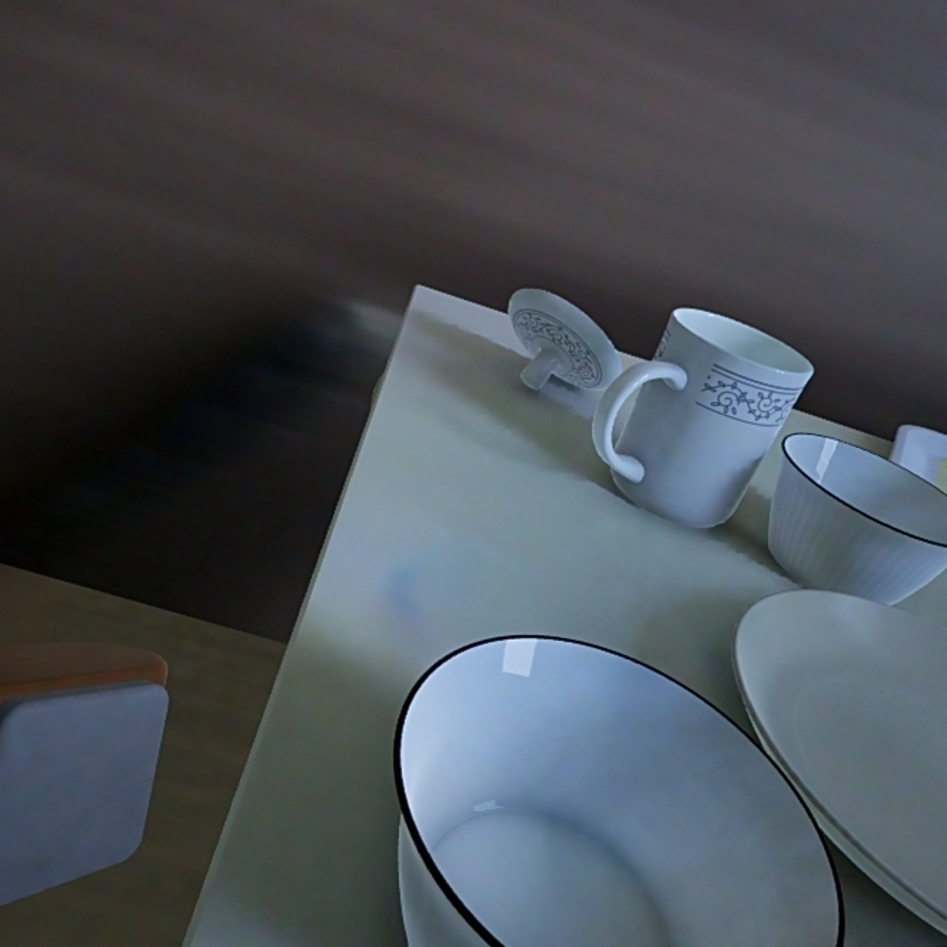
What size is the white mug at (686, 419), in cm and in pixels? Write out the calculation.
Real span: about 12.5 cm
Edge pixels: (639, 505), (741, 323)
Span in the image = sqrt((741 - 639)^2 + (505 - 323)^2) = 209 px
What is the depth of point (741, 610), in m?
0.431
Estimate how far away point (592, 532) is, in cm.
45.1
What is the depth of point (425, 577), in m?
0.369
